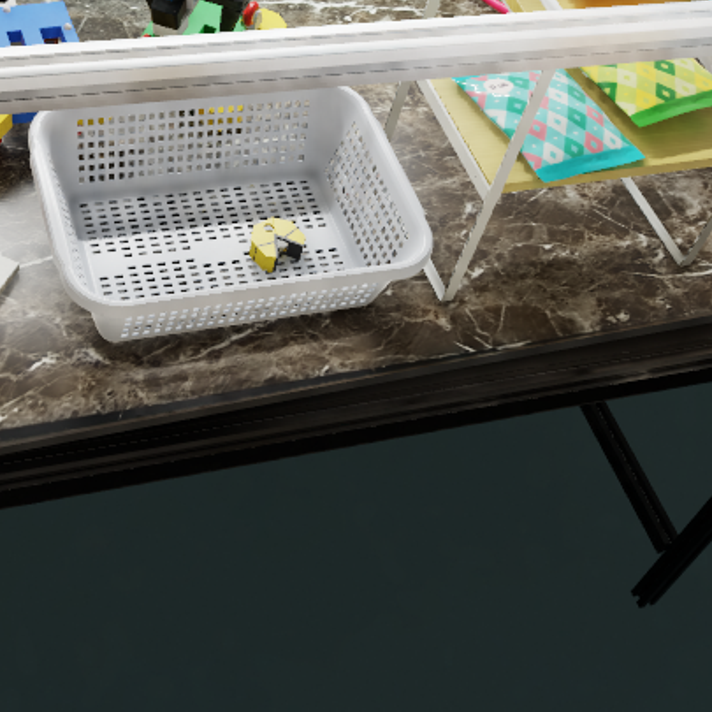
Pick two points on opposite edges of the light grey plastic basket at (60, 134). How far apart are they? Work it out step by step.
Physical span: about 35.9 cm
Opposite edges: (45, 231), (407, 179)
Apparent span = sqrt((407 - 45)^2 + (231 - 179)^2) = 366 px
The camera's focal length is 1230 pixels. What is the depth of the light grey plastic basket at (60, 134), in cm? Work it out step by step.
Depth = focal length * physical span / apparent span = 1230 * 35.9 / 366 = 120.6 cm
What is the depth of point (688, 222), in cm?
138.1
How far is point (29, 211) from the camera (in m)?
1.253
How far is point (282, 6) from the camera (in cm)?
152.8
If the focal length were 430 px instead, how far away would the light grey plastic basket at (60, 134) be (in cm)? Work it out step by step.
Depth = focal length * physical span / apparent span = 430 * 35.9 / 366 = 42.2 cm
